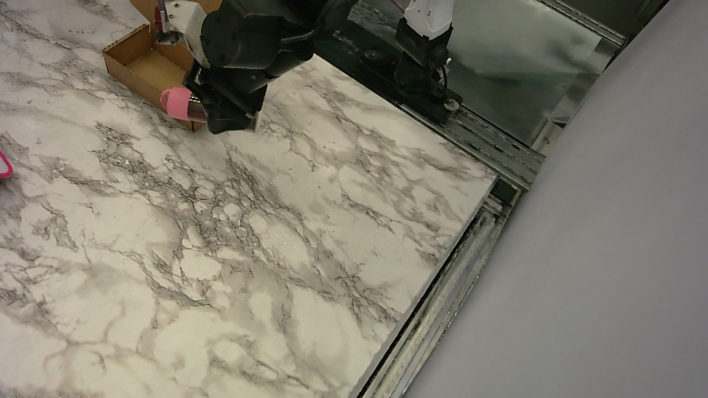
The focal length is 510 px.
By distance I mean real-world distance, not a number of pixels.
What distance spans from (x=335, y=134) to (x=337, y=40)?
236mm

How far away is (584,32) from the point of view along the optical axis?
3.884 feet

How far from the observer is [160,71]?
2.828ft

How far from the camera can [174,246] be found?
0.703 meters

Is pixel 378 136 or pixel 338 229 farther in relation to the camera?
pixel 378 136

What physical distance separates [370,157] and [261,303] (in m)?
0.313

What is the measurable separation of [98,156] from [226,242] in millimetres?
237

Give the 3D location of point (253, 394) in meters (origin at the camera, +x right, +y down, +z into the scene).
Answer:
(-0.124, 0.240, 0.622)

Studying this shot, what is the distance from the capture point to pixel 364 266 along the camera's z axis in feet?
2.447

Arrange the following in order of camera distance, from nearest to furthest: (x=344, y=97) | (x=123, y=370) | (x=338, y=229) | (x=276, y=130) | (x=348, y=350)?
(x=123, y=370) < (x=348, y=350) < (x=338, y=229) < (x=276, y=130) < (x=344, y=97)

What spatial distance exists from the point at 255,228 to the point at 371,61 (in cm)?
40.8

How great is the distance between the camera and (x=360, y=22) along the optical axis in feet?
3.406

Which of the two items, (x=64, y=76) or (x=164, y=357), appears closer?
(x=164, y=357)

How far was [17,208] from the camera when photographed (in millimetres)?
686

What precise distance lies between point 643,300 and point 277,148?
63.1 centimetres

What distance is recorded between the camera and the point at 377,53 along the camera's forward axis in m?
0.962

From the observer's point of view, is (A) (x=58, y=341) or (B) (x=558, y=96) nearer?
(A) (x=58, y=341)

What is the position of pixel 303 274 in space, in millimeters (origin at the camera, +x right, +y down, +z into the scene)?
(-71, 107, 720)

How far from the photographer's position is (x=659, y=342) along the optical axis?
0.790 feet

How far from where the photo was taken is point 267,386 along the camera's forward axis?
630mm

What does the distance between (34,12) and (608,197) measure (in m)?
0.943

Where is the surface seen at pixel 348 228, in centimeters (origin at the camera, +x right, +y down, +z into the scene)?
(-0.9, 4.4, 77.5)

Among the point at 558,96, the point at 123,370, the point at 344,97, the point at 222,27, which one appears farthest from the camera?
the point at 558,96
